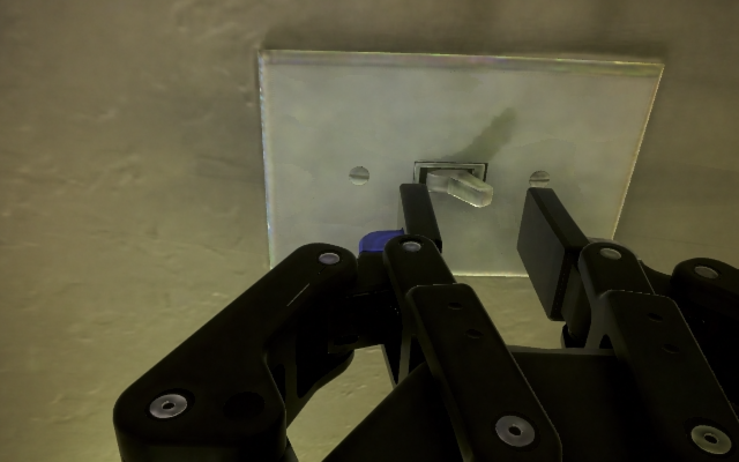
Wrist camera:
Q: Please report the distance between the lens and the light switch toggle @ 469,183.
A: Roughly 19 cm.
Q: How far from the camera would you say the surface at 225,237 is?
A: Roughly 21 cm.
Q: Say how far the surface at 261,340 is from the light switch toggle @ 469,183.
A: Roughly 11 cm.
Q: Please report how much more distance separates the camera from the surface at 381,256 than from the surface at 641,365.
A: Roughly 4 cm.
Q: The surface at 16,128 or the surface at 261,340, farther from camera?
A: The surface at 16,128.
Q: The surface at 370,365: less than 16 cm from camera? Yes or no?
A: No.
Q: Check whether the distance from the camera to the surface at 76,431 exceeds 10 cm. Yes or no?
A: Yes.
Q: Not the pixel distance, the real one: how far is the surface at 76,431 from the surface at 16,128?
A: Roughly 14 cm.
